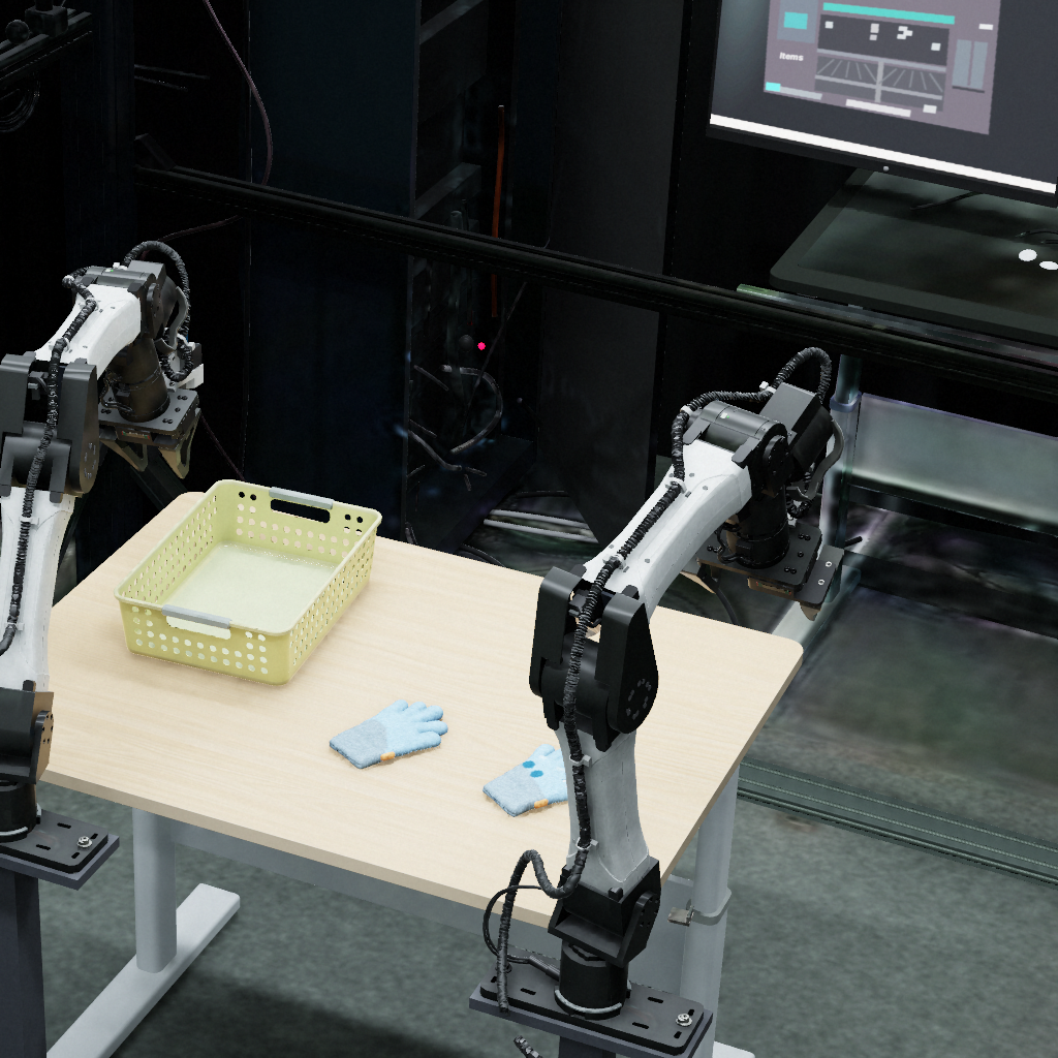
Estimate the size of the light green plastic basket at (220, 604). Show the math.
Actual span ≈ 23.9 cm
Edges: (144, 556), (351, 603)
Span in the image = √((351 − 144)² + (603 − 556)²) = 212 px
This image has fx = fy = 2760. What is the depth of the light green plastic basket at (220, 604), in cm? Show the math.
Depth = focal length × actual span / span in the image = 2760 × 23.9 / 212 = 311.2 cm
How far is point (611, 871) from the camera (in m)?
2.426
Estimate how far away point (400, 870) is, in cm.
272.2
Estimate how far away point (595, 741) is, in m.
2.320
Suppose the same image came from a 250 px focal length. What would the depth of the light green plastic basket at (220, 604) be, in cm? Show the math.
Depth = focal length × actual span / span in the image = 250 × 23.9 / 212 = 28.2 cm
